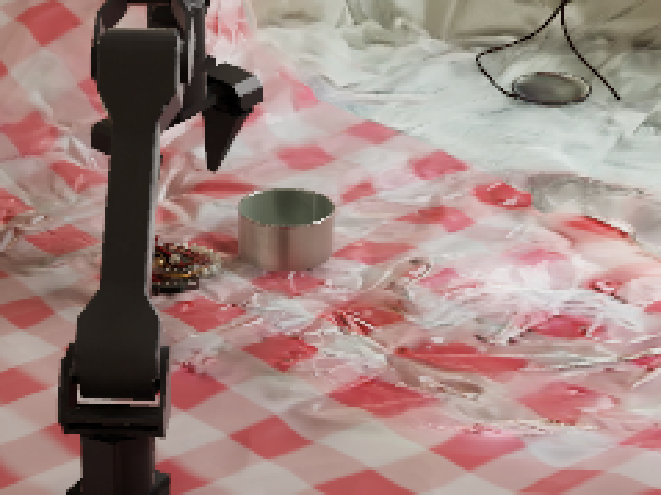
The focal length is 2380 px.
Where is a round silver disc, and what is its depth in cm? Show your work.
Position in the image: (546, 95)
Opposite edges: (512, 89), (591, 89)
Size in the image = 591 - 512 = 79 px
Actual size ≈ 9.5 cm
Depth = focal length × actual size / size in the image = 2380 × 9.5 / 79 = 286.2 cm
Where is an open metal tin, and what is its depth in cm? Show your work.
Position in the image: (291, 236)
Opposite edges: (237, 229), (334, 229)
Size in the image = 334 - 237 = 97 px
Actual size ≈ 9.8 cm
Depth = focal length × actual size / size in the image = 2380 × 9.8 / 97 = 240.5 cm
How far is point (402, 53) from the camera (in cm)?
298.3
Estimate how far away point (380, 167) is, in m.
2.669
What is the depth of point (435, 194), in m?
2.595
